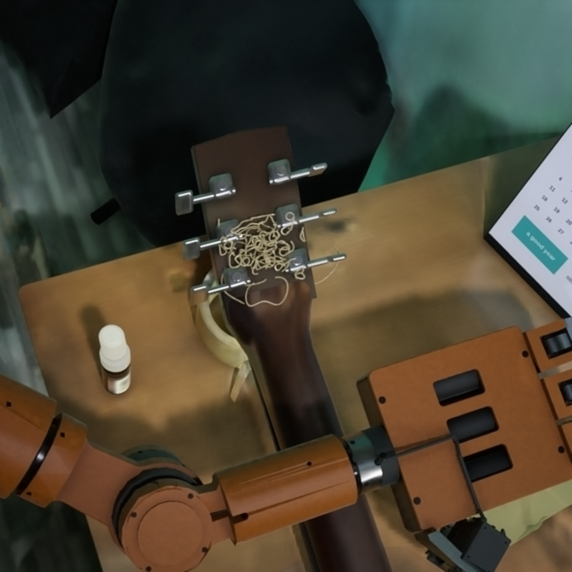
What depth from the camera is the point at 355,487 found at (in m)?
0.66

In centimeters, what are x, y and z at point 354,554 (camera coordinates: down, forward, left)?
(20.8, 74.7, -5.3)

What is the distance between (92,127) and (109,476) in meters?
1.19

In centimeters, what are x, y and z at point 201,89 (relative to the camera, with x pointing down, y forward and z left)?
(-26.7, 131.1, 11.5)

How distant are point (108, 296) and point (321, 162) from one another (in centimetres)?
49.6

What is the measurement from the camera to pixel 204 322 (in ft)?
2.75

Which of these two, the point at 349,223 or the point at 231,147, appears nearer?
the point at 231,147

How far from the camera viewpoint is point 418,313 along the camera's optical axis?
0.92 metres

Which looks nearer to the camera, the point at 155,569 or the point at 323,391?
the point at 155,569

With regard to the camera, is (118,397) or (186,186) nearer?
(118,397)

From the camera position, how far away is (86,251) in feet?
5.41

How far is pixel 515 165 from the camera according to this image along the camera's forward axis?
99.8 cm

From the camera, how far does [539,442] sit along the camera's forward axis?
2.269 ft

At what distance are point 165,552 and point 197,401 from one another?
0.23 m

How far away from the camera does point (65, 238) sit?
1.66 m

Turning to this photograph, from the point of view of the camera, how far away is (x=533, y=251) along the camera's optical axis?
0.92 m
